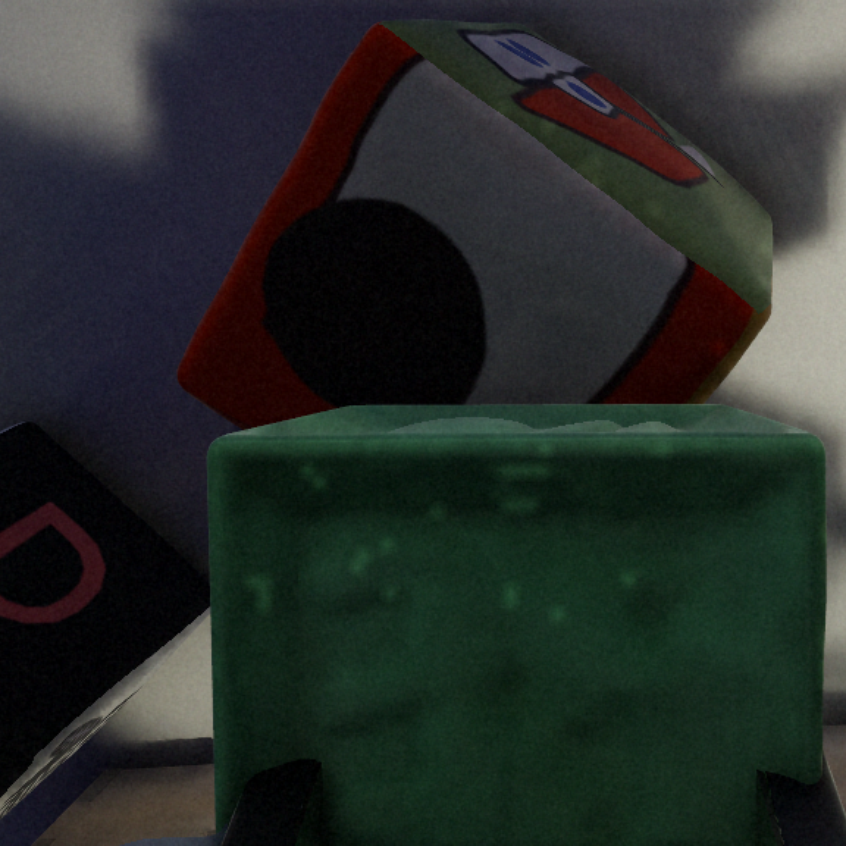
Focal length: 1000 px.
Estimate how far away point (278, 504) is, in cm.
8.9
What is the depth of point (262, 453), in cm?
8.6
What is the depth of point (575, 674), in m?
0.090
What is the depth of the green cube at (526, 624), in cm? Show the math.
True size ≈ 5.3 cm
Endpoints: (210, 624), (825, 624)
Size in pixels = 825 - 210 = 615 px
Depth = focal length · true size / size in pixels = 1000 · 5.3 / 615 = 8.6 cm
